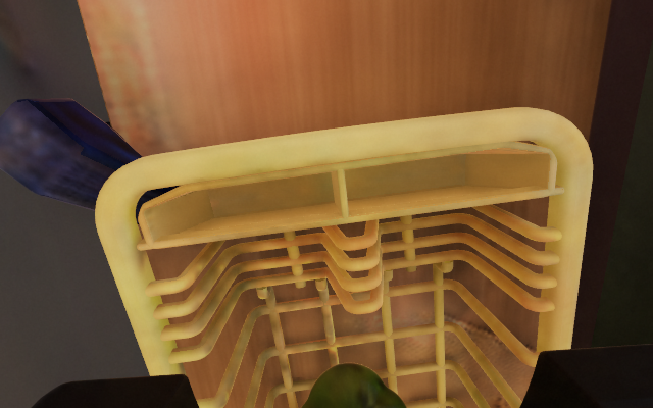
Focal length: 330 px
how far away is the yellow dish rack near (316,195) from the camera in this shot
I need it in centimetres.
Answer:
12.6
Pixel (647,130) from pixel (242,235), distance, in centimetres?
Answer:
13.3
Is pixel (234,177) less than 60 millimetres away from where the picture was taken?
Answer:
no
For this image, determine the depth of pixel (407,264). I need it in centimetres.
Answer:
13.6
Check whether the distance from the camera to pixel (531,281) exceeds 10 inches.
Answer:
no
